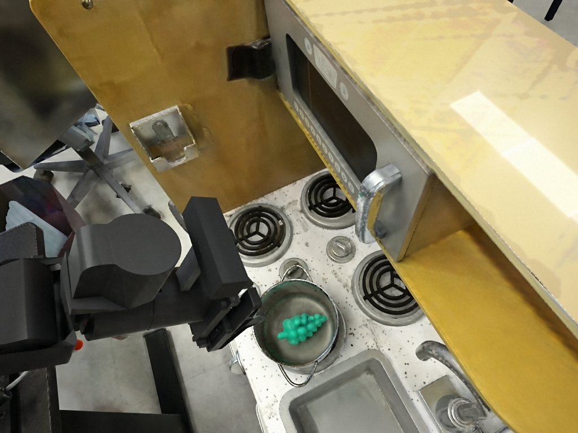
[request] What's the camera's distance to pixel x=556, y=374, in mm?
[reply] 323
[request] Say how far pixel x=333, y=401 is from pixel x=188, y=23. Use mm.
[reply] 596
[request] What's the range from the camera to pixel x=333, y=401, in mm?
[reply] 609
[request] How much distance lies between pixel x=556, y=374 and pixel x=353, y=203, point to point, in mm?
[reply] 249
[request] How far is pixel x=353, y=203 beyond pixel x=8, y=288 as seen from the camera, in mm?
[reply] 168
